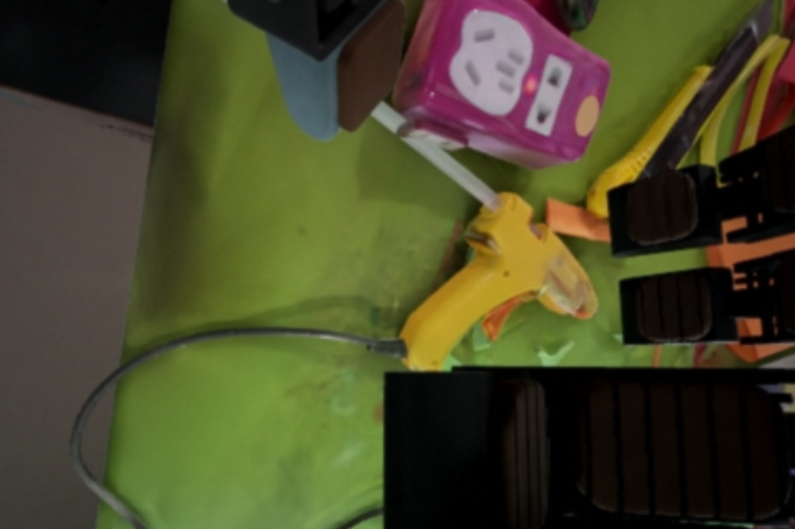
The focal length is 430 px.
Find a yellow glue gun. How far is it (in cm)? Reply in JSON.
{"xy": [548, 269], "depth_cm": 25.0}
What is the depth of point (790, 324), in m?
0.093
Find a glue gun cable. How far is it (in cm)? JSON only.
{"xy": [145, 355], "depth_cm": 20.5}
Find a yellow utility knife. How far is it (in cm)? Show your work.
Location: (712, 87)
Endpoints: (673, 92), (708, 122)
Span in pixels = sqrt((708 - 673)**2 + (122 - 92)**2) = 46 px
Physical span ~ 3.0 cm
Distance from the camera = focal length * physical span / span in pixels = 430 * 3.0 / 46 = 28.0 cm
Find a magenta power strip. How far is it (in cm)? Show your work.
Location: (518, 62)
Endpoints: (411, 40), (602, 107)
Span in pixels = sqrt((602 - 411)**2 + (107 - 40)**2) = 202 px
Physical span ~ 10.1 cm
Distance from the camera = focal length * physical span / span in pixels = 430 * 10.1 / 202 = 21.5 cm
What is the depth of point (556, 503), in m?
0.062
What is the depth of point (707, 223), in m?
0.110
